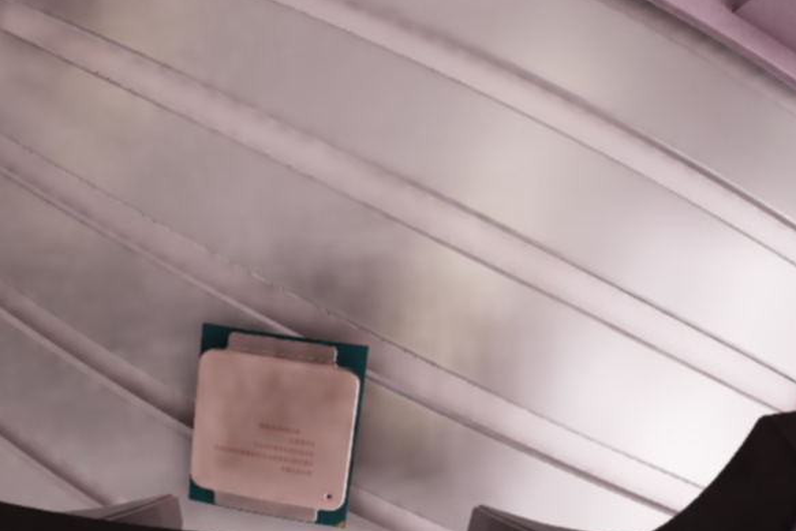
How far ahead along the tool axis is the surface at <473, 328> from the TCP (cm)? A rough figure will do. 3
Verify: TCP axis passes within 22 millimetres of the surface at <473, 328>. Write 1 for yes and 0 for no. 0
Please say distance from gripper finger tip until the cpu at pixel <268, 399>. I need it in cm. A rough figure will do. 3
